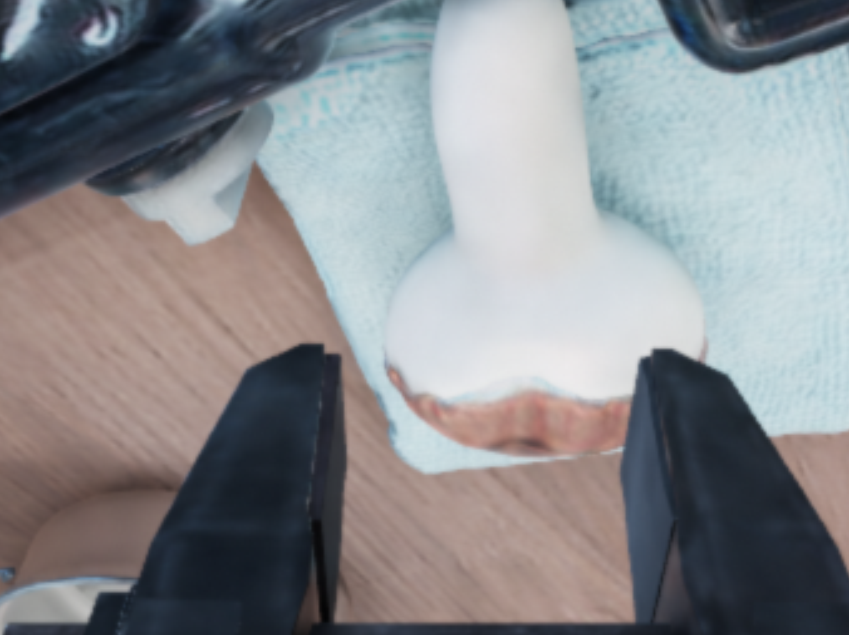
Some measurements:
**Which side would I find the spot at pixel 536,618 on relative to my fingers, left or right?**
right

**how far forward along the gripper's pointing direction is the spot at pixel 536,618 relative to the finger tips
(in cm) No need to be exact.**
9

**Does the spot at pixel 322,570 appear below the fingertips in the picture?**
yes

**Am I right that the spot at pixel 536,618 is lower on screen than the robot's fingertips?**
yes

